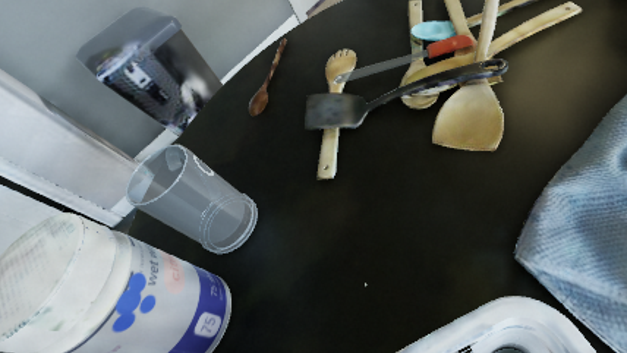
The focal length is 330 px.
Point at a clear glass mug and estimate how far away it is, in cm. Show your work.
Pixel: (221, 214)
Edge pixels: (139, 165), (252, 231)
Apparent size = √((252 - 139)² + (231 - 165)²) = 131 px
Actual size ≈ 16.9 cm
Distance = focal length · actual size / apparent size = 330 · 16.9 / 131 = 42.6 cm
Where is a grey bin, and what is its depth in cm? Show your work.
Pixel: (126, 57)
Edge pixels: (124, 98), (181, 30)
Apparent size = √((181 - 124)² + (98 - 30)²) = 89 px
Actual size ≈ 36.9 cm
Distance = focal length · actual size / apparent size = 330 · 36.9 / 89 = 136.8 cm
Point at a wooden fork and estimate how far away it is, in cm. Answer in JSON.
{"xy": [327, 145], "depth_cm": 51.4}
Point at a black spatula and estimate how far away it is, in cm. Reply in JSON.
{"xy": [317, 117], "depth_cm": 53.8}
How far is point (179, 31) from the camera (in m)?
1.404
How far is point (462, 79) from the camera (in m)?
0.474
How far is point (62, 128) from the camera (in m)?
1.432
